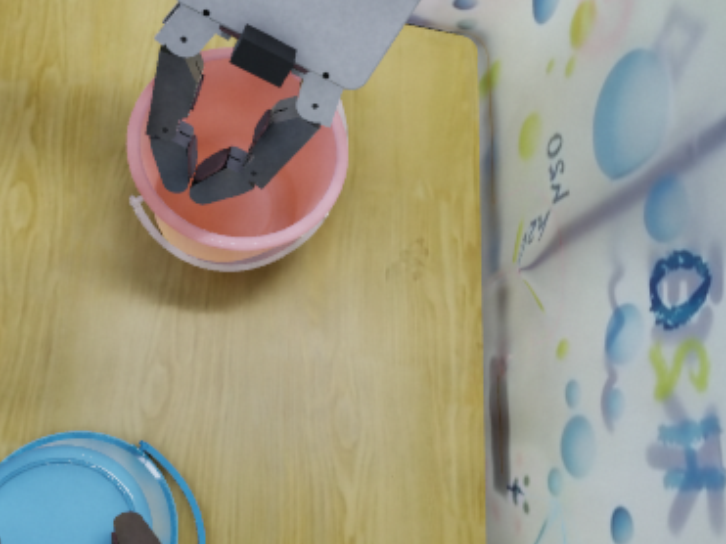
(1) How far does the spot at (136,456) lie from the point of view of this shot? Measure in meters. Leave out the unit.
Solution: 0.847
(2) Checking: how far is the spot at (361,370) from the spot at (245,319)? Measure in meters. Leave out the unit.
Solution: 0.140
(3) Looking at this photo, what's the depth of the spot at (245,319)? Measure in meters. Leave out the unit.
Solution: 0.916
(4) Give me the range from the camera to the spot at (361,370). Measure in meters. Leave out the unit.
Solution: 0.933
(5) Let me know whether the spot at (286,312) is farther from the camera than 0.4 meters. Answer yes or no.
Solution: yes
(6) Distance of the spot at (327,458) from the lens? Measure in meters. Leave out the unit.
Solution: 0.898
